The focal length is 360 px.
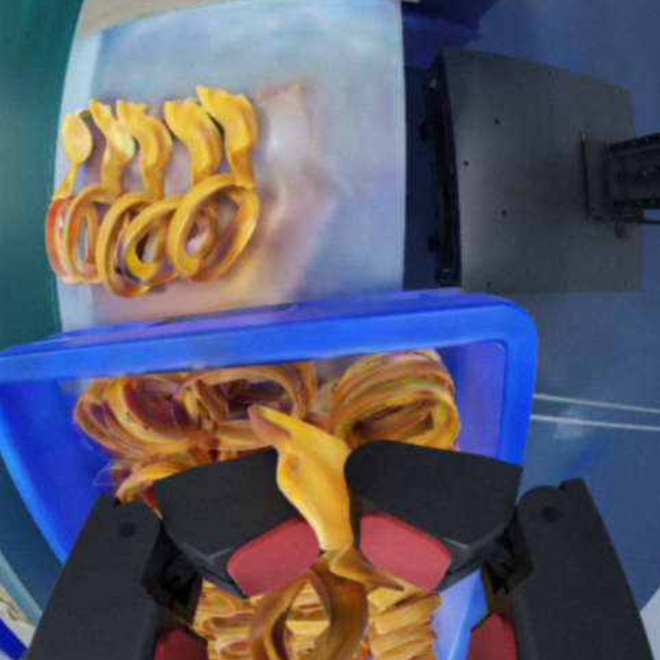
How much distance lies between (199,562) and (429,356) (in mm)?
195

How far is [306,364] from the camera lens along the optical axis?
0.249 m

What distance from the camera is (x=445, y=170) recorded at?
0.736m

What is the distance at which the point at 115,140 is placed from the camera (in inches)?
10.15

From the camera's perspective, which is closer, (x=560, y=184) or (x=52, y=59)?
(x=52, y=59)

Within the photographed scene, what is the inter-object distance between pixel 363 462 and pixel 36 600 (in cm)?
99.7

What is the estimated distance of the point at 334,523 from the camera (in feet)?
0.305

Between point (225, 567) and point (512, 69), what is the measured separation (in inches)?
34.03

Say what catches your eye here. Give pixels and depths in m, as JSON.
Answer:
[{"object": "twisted yellow-orange strip", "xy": [322, 481], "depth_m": 0.093}]

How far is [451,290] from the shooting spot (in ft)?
0.983

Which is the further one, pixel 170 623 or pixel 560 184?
pixel 560 184

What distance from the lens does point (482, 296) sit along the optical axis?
0.217 meters

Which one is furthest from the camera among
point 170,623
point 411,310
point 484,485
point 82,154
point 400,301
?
point 82,154

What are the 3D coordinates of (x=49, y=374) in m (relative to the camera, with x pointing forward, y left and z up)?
(0.205, 0.201, -0.031)

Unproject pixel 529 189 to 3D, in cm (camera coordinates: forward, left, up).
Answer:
(61.3, -39.7, 28.1)

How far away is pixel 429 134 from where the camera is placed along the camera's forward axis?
0.740 m

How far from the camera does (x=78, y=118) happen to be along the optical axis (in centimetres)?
24.0

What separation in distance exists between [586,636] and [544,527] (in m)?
0.034
